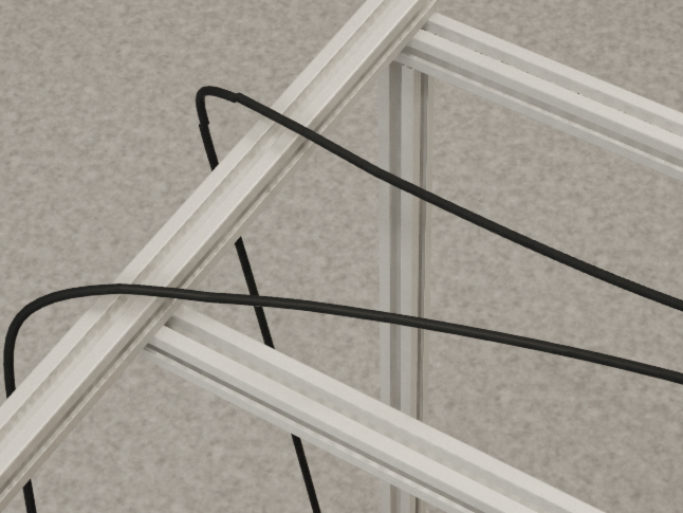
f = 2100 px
Query: Identify the one closer to the camera: pixel (236,333) or pixel (163,190).
Result: Pixel (236,333)
Query: Tell me if pixel (148,284) is farther away than pixel (123,6).
Result: No
Query: Where along the depth axis is pixel (145,440), counting from the camera, in feet?
Result: Approximately 5.3 feet
